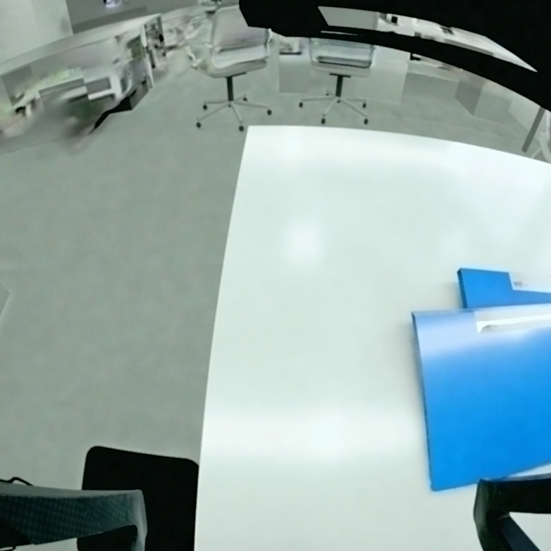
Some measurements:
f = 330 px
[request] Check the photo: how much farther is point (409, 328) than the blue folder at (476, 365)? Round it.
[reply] Close to 3 inches.
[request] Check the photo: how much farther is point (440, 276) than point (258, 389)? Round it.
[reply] Close to 4 inches.
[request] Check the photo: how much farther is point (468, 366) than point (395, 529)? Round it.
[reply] Close to 3 inches.
